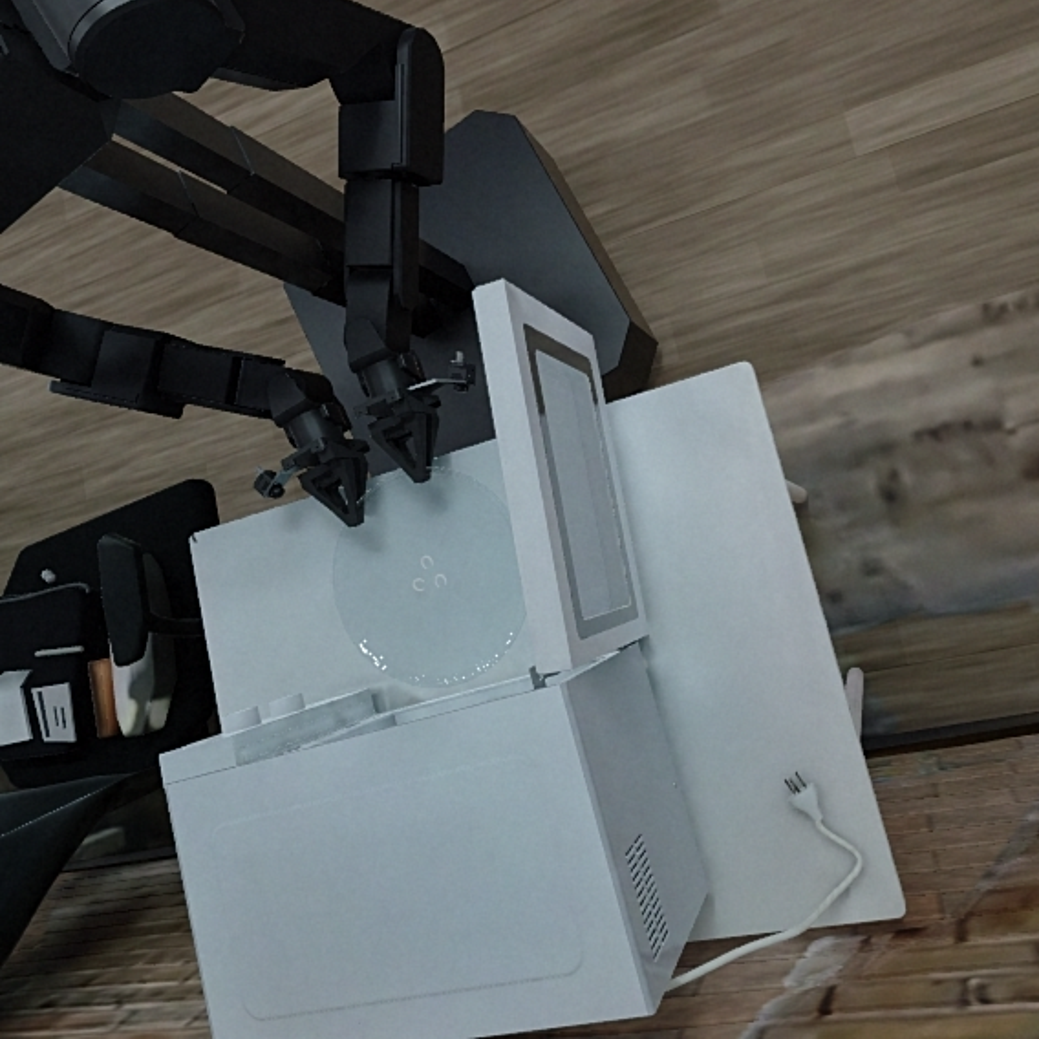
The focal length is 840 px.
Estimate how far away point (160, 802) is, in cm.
208.7
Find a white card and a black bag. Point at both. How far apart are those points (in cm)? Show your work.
White card: at (57, 703), depth ≈ 153.8 cm
Black bag: at (48, 621), depth ≈ 156.5 cm
Gap in the image plane ≈ 14.9 cm
Depth gap = 156.5 - 153.8 = 2.7 cm
Straight-line distance = √(gap in the image plane² + depth gap²) = √(14.9² + 2.7²) = 15.1 cm
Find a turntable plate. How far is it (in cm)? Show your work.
Pixel: (447, 624)
Opposite edges: (408, 477), (444, 687)
Size in pixels = √((444 - 408)² + (687 - 477)²) = 213 px
Real size ≈ 24.8 cm
Distance = focal length · real size / size in pixels = 840 · 24.8 / 213 = 97.8 cm
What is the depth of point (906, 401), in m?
1.596
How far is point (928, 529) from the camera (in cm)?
156.9
